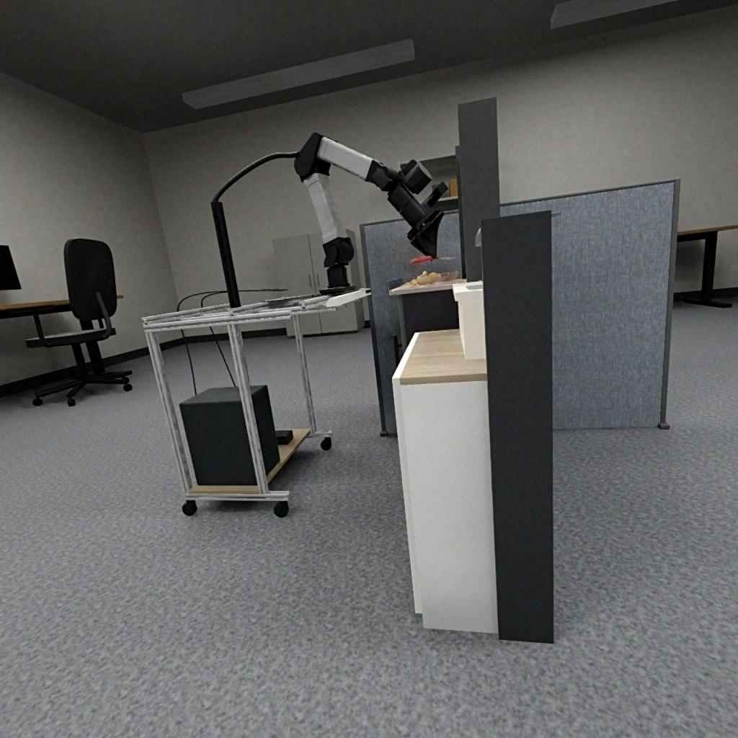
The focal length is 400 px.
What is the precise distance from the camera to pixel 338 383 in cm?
253.7

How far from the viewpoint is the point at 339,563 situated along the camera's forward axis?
0.926 m

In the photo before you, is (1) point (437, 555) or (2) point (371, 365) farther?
(2) point (371, 365)

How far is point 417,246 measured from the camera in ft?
3.602

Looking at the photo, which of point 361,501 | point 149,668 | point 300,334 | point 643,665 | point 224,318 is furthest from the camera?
point 300,334

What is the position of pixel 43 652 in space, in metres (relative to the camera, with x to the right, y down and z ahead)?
(-0.637, 0.555, 0.773)

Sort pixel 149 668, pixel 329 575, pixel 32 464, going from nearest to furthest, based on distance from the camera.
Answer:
1. pixel 149 668
2. pixel 329 575
3. pixel 32 464

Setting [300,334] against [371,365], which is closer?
[300,334]

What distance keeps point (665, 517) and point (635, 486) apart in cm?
13.9

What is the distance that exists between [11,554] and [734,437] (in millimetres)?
2230

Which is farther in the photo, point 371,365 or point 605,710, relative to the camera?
point 371,365

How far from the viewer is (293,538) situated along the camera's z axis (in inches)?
40.73

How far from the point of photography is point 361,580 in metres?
0.865

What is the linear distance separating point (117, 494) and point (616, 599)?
1494 mm

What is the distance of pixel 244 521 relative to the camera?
3.731ft

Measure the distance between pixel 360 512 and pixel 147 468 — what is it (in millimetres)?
970

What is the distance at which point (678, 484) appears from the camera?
1.079m

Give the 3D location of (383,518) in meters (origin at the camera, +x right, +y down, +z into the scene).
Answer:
(0.040, 0.408, 1.077)

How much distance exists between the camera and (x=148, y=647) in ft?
2.487

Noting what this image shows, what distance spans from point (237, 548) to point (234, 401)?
385 millimetres

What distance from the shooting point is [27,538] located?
1.179 m

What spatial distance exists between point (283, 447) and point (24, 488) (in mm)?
1040

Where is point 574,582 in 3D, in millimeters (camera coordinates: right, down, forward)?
(415, 431, 796)
